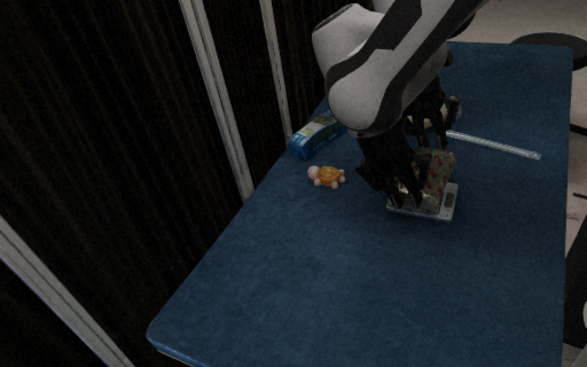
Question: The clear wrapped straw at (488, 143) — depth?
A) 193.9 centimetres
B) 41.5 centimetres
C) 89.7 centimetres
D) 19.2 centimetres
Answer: C)

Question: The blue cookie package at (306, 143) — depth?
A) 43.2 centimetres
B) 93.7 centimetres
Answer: B)

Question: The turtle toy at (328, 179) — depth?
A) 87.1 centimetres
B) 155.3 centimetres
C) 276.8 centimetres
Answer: A)

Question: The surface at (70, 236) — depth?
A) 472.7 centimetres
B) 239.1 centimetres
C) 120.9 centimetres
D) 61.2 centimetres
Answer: D)

